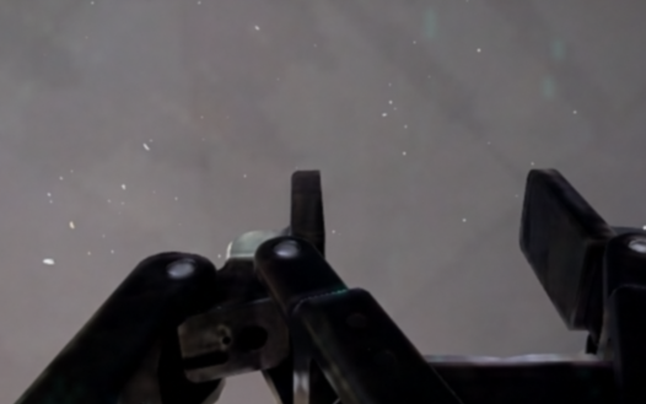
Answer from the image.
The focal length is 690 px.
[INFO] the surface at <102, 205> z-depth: 32.4 centimeters
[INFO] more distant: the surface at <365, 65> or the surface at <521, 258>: The surface at <521, 258>
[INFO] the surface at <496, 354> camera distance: 38.7 centimeters
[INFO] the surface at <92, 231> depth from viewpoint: 33.2 centimeters
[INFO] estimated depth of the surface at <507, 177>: 32.2 centimeters
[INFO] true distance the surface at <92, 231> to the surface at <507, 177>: 19.9 centimeters
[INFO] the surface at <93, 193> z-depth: 32.0 centimeters
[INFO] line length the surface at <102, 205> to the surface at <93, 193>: 0.7 centimeters
